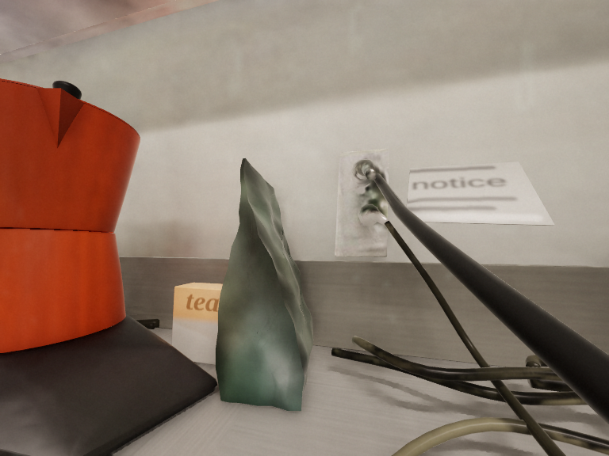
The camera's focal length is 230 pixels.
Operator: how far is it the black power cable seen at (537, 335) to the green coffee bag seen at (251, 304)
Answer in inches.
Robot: Around 6.2 in.
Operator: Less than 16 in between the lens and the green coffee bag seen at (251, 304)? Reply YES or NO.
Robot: YES
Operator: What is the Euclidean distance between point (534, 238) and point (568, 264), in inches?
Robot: Close to 1.5 in.
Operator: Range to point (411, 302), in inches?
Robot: That's 9.5 in.
